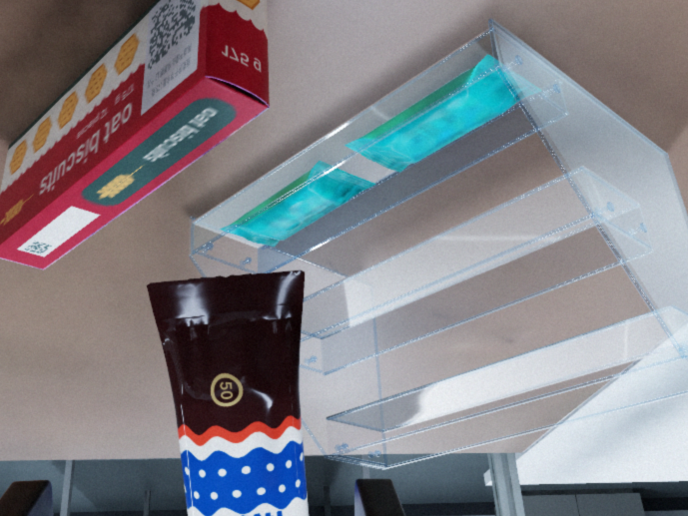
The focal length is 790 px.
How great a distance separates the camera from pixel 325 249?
0.72m

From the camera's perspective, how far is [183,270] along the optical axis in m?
0.74

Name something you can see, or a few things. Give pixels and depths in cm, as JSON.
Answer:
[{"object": "clear acrylic stand", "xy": [413, 299], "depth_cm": 64.6}, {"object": "snack bar", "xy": [254, 336], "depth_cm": 20.2}]

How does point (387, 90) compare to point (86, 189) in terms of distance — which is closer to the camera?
point (86, 189)

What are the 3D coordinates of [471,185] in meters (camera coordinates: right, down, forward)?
(0.101, -0.058, 0.637)

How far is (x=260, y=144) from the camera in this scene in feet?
1.86

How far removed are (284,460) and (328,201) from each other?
0.40 m

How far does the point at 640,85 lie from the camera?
0.54 meters

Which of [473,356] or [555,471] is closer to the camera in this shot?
[473,356]

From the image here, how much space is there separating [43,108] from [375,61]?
223 mm

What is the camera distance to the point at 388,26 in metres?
0.47

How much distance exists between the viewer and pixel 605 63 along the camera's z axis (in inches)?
20.23

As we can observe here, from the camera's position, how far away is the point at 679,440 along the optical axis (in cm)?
146.0

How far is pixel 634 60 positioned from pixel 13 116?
1.343 ft

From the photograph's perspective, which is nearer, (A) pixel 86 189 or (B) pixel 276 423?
(B) pixel 276 423

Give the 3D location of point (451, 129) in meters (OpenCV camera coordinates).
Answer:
(0.071, -0.085, 0.526)

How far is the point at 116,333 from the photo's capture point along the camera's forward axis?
871mm

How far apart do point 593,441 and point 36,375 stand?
3.133 feet
